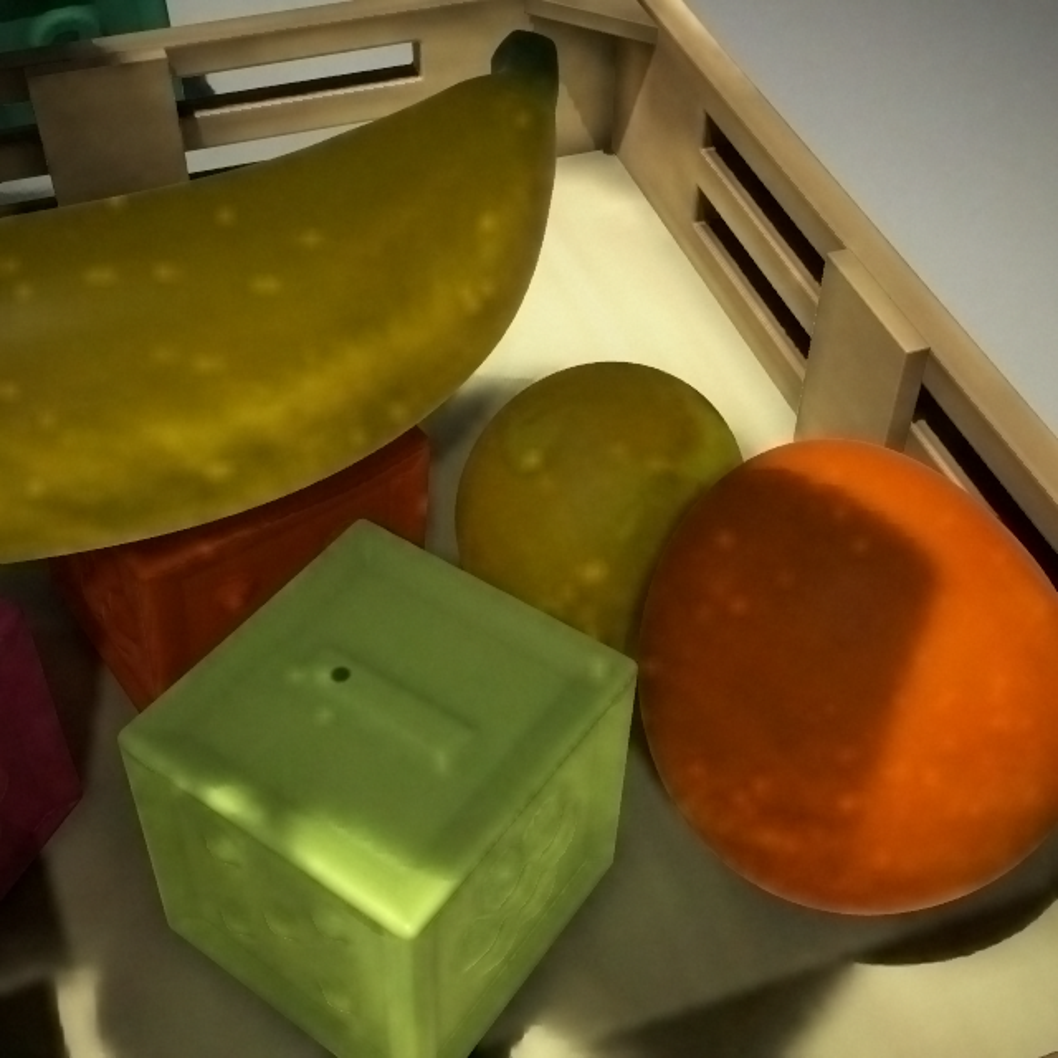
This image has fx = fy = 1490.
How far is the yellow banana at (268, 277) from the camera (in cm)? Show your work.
True span ≈ 3.9 cm
Opposite edges: (229, 170), (339, 471)
Span in pixels = sqrt((339 - 229)^2 + (471 - 170)^2) = 320 px
Distance = focal length * true span / span in pixels = 1490 * 3.9 / 320 = 18.2 cm
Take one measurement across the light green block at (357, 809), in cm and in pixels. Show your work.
True span ≈ 7.5 cm
Opposite edges: (233, 975), (516, 598)
Span in pixels = sqrt((516 - 233)^2 + (975 - 598)^2) = 471 px
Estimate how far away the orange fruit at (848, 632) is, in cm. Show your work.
True span ≈ 7.0 cm
Opposite edges: (848, 439), (848, 914)
Span in pixels = 914 - 439 = 475 px
Distance = focal length * true span / span in pixels = 1490 * 7.0 / 475 = 22.0 cm
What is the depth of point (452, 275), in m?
0.185
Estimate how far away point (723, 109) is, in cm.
33.3
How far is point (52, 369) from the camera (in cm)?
16.6
